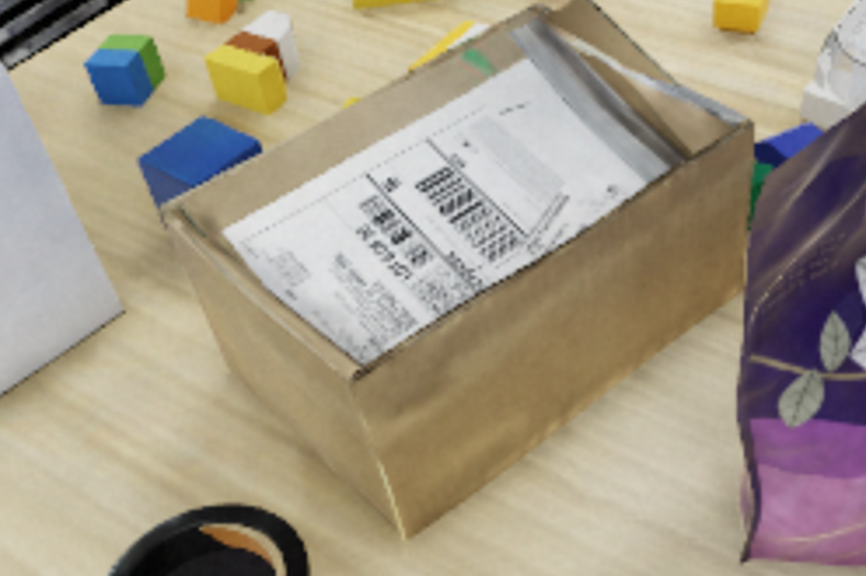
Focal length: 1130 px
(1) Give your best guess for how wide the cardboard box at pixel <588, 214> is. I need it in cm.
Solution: 25.8
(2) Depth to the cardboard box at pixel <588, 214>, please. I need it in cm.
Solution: 55.0
